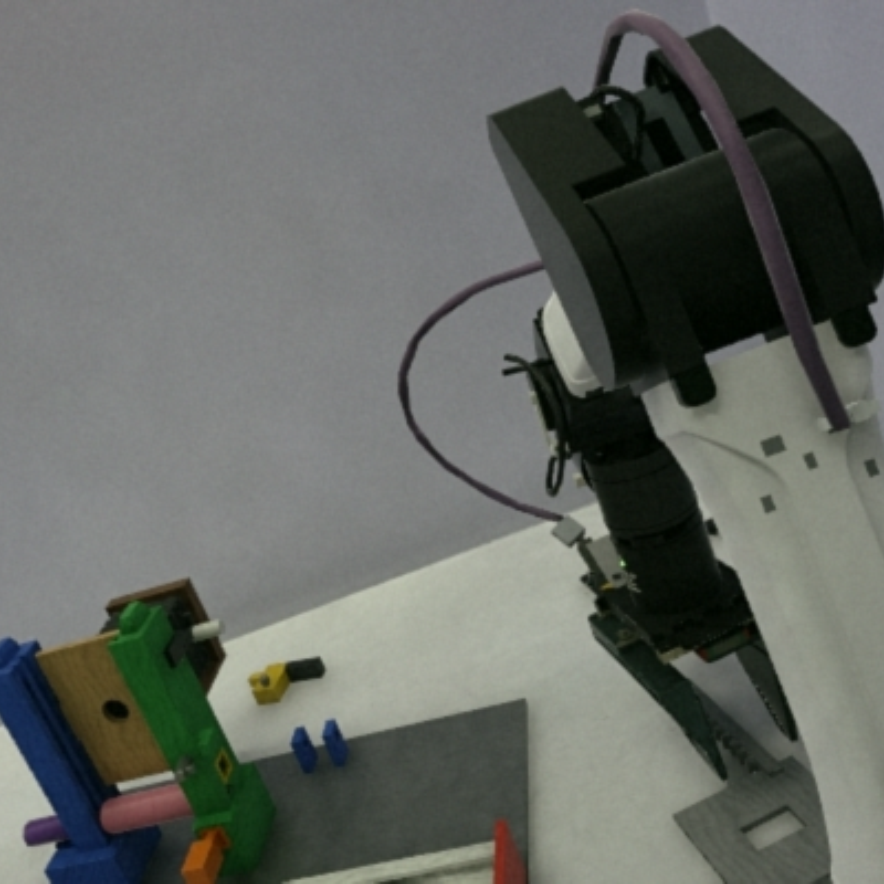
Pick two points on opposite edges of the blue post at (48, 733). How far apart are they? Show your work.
Actual size ≈ 16.8 cm
Edge pixels: (5, 639), (101, 848)
Apparent size = √((101 - 5)² + (848 - 639)²) = 230 px
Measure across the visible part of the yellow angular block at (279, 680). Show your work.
Actual size ≈ 6.8 cm
Edge pixels: (254, 695), (320, 657)
Apparent size = √((320 - 254)² + (695 - 657)²) = 76 px
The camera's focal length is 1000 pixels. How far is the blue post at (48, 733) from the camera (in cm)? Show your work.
Distance from the camera = focal length · actual size / apparent size = 1000 · 16.8 / 230 = 73.0 cm
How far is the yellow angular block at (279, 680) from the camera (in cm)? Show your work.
Distance from the camera = focal length · actual size / apparent size = 1000 · 6.8 / 76 = 89.5 cm
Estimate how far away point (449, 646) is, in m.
0.890
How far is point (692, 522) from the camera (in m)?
0.589
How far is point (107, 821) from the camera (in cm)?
71.0
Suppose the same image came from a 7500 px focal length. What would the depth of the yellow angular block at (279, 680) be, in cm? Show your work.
Distance from the camera = focal length · actual size / apparent size = 7500 · 6.8 / 76 = 671.1 cm
